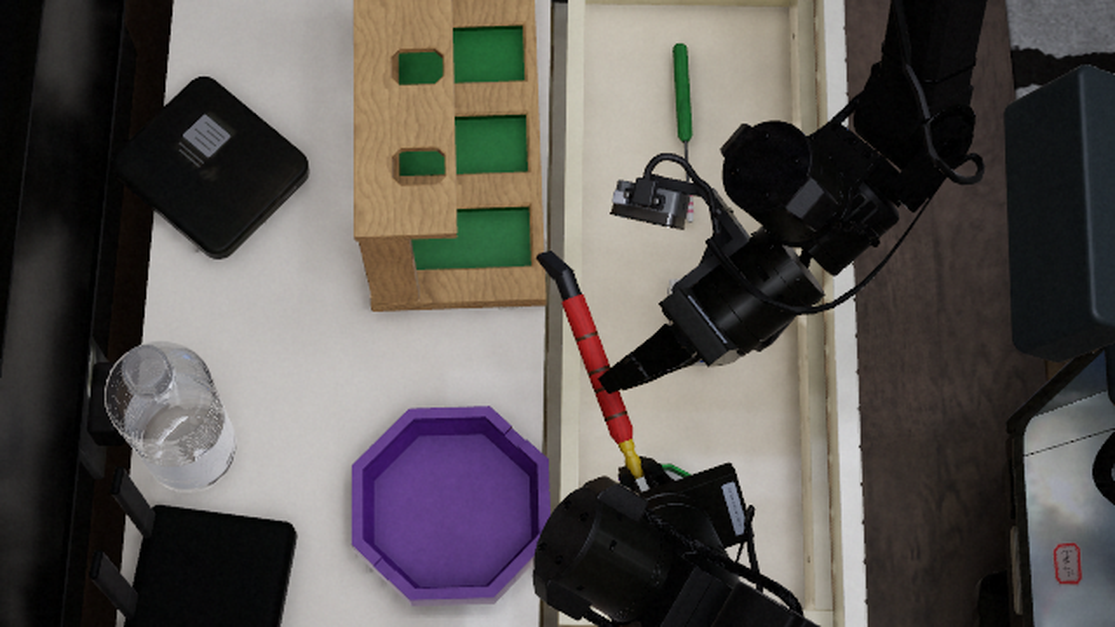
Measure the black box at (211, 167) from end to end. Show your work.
True size ≈ 12.1 cm
Edges: (153, 116), (269, 217)
Apparent size = √((269 − 153)² + (217 − 116)²) = 154 px
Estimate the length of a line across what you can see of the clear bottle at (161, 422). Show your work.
True size ≈ 6.6 cm
Edges: (127, 440), (217, 395)
Apparent size = √((217 − 127)² + (440 − 395)²) = 101 px
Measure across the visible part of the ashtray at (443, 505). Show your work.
True size ≈ 13.8 cm
Edges: (351, 505), (550, 505)
Apparent size = 550 − 351 = 199 px
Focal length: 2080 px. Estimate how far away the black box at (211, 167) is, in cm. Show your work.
Depth = focal length × true size ÷ apparent size = 2080 × 12.1 ÷ 154 = 163.4 cm
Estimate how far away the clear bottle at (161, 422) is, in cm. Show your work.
Depth = focal length × true size ÷ apparent size = 2080 × 6.6 ÷ 101 = 135.9 cm
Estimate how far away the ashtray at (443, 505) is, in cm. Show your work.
Depth = focal length × true size ÷ apparent size = 2080 × 13.8 ÷ 199 = 144.2 cm
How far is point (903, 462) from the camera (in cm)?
193.0
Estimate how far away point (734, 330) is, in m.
1.278
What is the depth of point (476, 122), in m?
1.571
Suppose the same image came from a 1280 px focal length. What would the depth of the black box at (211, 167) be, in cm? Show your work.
Depth = focal length × true size ÷ apparent size = 1280 × 12.1 ÷ 154 = 100.6 cm
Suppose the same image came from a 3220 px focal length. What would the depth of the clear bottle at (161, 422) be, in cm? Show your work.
Depth = focal length × true size ÷ apparent size = 3220 × 6.6 ÷ 101 = 210.4 cm
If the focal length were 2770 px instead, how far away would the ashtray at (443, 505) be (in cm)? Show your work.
Depth = focal length × true size ÷ apparent size = 2770 × 13.8 ÷ 199 = 192.1 cm
